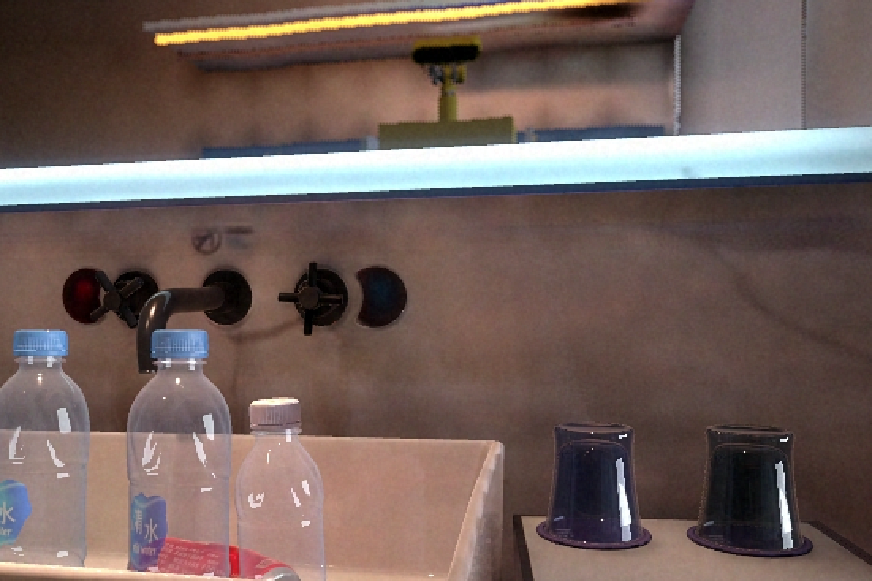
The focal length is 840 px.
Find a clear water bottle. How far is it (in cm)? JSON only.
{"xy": [190, 420], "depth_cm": 47.4}
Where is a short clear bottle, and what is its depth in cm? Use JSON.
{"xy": [291, 537], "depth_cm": 49.8}
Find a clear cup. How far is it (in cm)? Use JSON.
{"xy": [589, 482], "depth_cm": 64.2}
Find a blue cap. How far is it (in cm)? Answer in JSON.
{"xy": [176, 341], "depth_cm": 48.5}
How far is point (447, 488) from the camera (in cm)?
71.9
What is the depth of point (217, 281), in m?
0.870
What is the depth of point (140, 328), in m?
0.690
